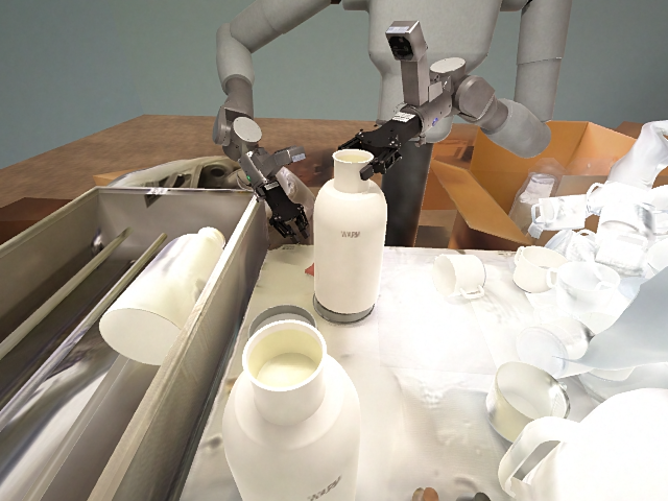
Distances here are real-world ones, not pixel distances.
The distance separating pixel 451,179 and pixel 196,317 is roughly 99.6 cm.
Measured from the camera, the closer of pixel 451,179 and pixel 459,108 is pixel 459,108.
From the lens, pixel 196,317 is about 47.4 cm away.
